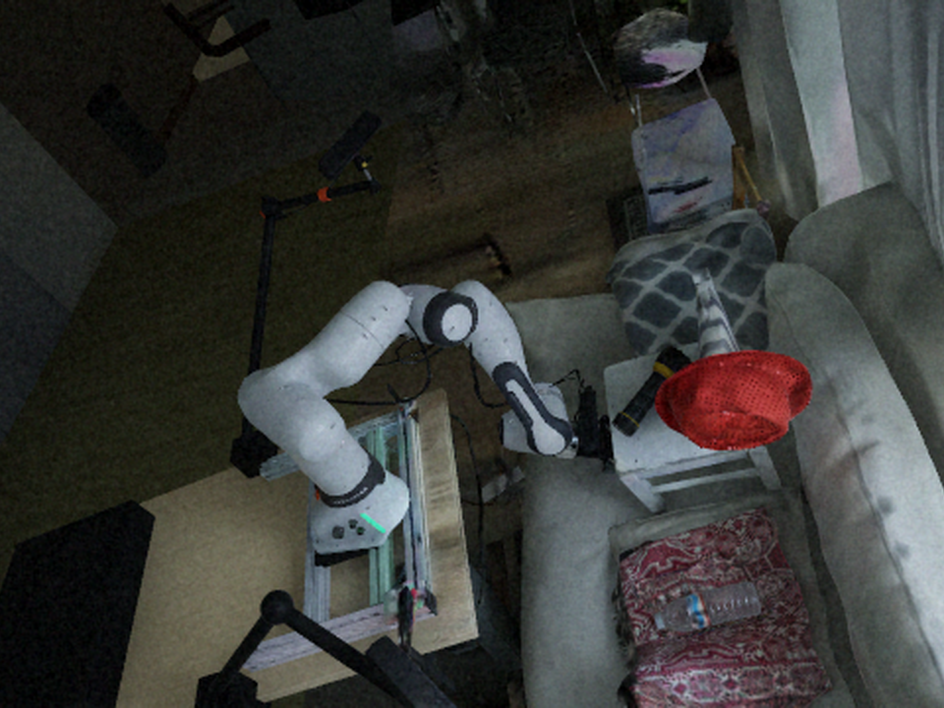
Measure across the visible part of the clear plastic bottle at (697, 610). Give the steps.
Real span ≈ 17.7 cm
Edges: (663, 619), (757, 596)
Span in pixels = √((757 − 663)² + (619 − 596)²) = 97 px
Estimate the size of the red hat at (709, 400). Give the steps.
Real span ≈ 26.0 cm
Edges: (655, 400), (809, 400)
Span in pixels = 809 − 655 = 154 px
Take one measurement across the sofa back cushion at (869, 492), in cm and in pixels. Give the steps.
Real span ≈ 21.6 cm
Edges: (810, 511), (936, 472)
Span in pixels = √((936 − 810)² + (511 − 472)²) = 132 px
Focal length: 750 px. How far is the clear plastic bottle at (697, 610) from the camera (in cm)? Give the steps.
Distance = focal length × real span / span in pixels = 750 × 17.7 / 97 = 136.9 cm
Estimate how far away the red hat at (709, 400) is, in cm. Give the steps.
Distance = focal length × real span / span in pixels = 750 × 26.0 / 154 = 126.6 cm
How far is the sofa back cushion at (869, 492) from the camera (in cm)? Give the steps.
Distance = focal length × real span / span in pixels = 750 × 21.6 / 132 = 122.7 cm
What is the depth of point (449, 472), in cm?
159.7
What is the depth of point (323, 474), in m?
1.373
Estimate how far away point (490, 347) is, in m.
1.513
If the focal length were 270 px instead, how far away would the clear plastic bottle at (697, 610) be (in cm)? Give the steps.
Distance = focal length × real span / span in pixels = 270 × 17.7 / 97 = 49.3 cm
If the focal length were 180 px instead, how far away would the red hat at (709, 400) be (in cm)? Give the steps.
Distance = focal length × real span / span in pixels = 180 × 26.0 / 154 = 30.4 cm
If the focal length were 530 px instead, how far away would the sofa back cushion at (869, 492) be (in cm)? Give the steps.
Distance = focal length × real span / span in pixels = 530 × 21.6 / 132 = 86.7 cm
